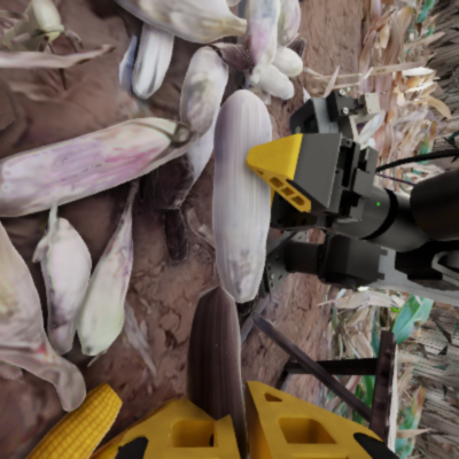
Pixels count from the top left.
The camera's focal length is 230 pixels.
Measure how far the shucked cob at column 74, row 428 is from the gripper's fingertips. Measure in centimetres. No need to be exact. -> 26
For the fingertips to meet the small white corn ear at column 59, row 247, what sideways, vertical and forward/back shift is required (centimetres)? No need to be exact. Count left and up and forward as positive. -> +14, +1, +14
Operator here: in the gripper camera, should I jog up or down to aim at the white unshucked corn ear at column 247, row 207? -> up
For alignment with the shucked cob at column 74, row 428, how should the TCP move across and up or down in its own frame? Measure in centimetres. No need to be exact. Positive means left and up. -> +14, -18
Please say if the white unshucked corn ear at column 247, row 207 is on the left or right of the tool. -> right
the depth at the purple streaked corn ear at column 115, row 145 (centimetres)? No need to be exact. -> 22
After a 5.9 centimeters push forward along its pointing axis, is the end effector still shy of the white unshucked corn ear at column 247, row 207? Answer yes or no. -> Yes
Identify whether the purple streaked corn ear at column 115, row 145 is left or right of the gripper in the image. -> left
